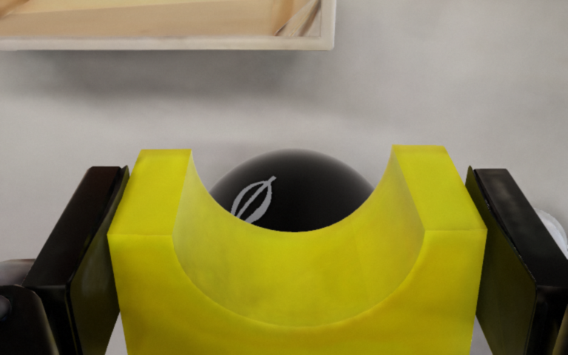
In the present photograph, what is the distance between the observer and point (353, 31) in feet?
0.91

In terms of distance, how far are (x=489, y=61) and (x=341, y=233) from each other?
0.17 meters

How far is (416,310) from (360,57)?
18.1 cm

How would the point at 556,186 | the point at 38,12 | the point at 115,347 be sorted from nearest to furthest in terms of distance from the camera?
the point at 38,12, the point at 556,186, the point at 115,347

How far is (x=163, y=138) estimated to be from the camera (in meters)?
0.30

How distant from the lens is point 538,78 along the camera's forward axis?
28.5 centimetres

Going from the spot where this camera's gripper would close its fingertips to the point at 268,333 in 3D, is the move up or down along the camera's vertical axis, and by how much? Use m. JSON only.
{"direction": "down", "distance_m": 0.023}

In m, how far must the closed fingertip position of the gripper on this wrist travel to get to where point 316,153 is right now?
0.14

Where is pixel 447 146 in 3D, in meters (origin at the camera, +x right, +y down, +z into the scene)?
(0.072, -0.014, 0.300)

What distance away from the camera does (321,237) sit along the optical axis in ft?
0.46

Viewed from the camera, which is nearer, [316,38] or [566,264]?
[566,264]

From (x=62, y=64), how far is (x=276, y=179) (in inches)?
4.25

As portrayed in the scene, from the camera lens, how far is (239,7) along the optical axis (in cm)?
24.3

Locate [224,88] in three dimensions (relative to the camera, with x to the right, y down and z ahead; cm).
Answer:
(-2.5, -3.8, 28.8)

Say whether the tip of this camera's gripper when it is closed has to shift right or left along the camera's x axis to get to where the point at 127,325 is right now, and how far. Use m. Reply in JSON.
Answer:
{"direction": "left", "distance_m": 0.029}

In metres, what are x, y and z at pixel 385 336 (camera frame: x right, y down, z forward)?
(0.018, 0.027, 0.118)

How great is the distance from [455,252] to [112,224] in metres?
0.06

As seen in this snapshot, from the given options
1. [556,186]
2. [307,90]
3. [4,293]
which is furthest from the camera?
[556,186]

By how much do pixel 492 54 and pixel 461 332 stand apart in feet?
0.62

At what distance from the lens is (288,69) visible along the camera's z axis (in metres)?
0.28

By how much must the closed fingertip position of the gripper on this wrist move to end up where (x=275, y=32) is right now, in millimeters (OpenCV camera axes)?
(-5, -49, 80)

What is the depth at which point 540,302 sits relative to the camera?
0.303 feet

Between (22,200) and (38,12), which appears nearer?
(38,12)

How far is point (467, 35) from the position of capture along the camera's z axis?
27.7 cm

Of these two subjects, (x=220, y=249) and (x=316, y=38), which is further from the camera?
(x=316, y=38)

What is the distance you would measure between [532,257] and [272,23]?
14.7 centimetres

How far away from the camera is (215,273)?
12.1 cm
